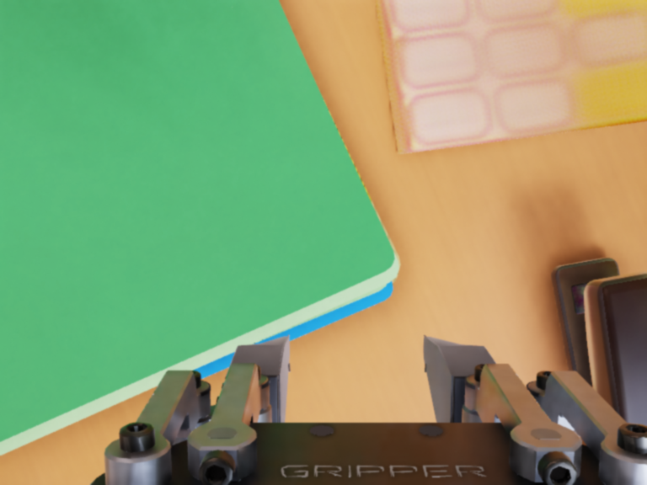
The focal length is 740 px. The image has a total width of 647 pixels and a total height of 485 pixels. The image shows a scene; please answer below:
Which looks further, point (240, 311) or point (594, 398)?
point (240, 311)

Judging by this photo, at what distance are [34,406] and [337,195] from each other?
159mm

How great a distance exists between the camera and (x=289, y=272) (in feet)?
1.074

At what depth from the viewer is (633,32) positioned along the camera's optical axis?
14.81 inches

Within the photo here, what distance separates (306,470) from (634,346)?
23.8 cm

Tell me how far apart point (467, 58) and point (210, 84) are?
129 millimetres

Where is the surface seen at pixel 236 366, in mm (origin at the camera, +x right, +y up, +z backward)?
(-18, -25, -152)

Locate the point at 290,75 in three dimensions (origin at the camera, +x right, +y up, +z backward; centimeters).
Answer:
(-1.5, 7.6, -33.7)

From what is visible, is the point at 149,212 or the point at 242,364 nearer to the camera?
the point at 242,364

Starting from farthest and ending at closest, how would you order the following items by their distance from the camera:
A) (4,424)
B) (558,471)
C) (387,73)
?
1. (387,73)
2. (4,424)
3. (558,471)

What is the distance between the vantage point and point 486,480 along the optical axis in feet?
0.384

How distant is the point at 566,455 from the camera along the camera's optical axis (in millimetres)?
113

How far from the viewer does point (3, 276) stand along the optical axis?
1.062 feet

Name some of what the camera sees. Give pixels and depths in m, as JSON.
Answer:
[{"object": "blue folder", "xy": [316, 325], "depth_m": 0.328}]

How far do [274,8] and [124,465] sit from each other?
10.44 inches

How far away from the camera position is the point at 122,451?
11.3 cm

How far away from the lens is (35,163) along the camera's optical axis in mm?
330

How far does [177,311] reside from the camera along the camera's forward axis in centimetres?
32.4
